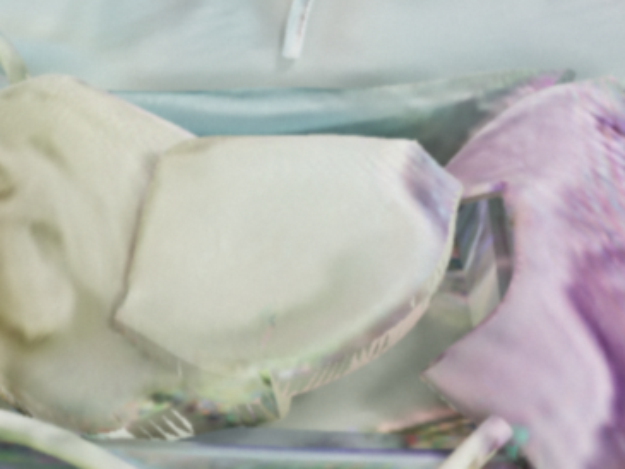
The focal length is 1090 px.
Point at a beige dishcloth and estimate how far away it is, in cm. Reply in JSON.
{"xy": [206, 254], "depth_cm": 24.6}
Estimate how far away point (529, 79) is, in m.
0.328
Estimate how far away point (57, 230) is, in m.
0.262
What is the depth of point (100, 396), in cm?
24.7
